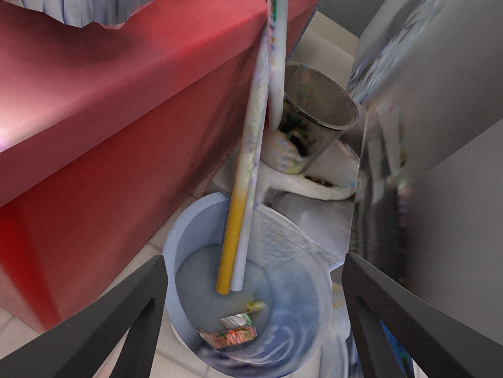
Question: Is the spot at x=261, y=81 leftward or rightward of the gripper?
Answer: Right

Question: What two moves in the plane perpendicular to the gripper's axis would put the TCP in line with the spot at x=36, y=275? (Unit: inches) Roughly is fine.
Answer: Left by 9 inches / down by 6 inches

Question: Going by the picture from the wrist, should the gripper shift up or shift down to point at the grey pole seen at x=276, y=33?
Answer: Up

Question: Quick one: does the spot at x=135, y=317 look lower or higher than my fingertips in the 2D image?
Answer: Lower

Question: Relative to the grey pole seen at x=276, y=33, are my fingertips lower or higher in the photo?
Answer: Lower

